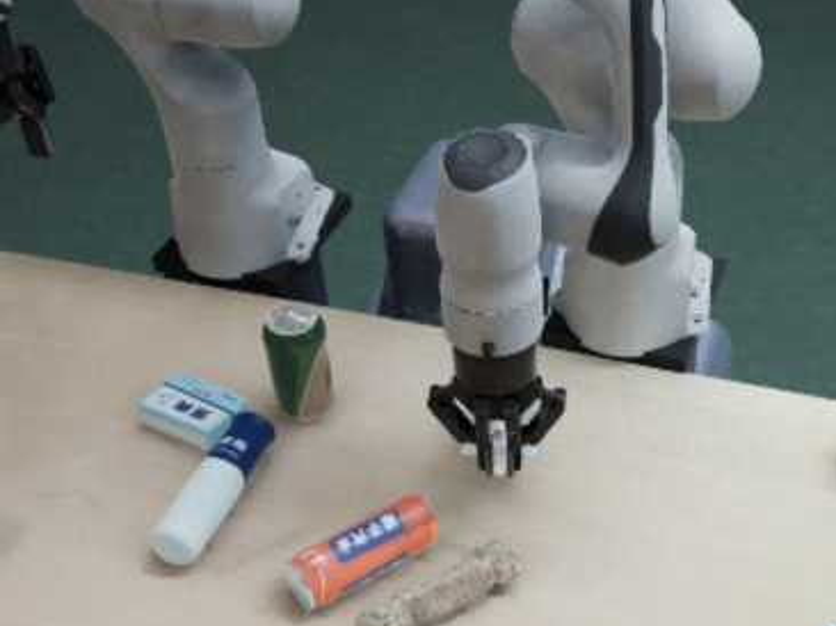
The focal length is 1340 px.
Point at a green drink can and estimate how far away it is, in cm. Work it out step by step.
Location: (309, 359)
Opposite edges: (289, 304), (309, 417)
Apparent size = √((309 − 289)² + (417 − 304)²) = 115 px
Physical size ≈ 12.2 cm
Depth = focal length × physical size / apparent size = 1340 × 12.2 / 115 = 142.2 cm
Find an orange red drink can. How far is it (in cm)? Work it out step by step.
Location: (318, 565)
Opposite edges: (292, 589), (433, 511)
Apparent size = √((433 − 292)² + (589 − 511)²) = 161 px
Physical size ≈ 15.0 cm
Depth = focal length × physical size / apparent size = 1340 × 15.0 / 161 = 124.8 cm
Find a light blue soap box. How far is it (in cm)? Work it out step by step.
Location: (174, 403)
Opposite edges: (180, 438), (204, 381)
Apparent size = √((204 − 180)² + (438 − 381)²) = 62 px
Physical size ≈ 6.9 cm
Depth = focal length × physical size / apparent size = 1340 × 6.9 / 62 = 149.1 cm
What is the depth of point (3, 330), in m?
1.564
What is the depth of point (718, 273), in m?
1.607
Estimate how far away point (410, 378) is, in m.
1.496
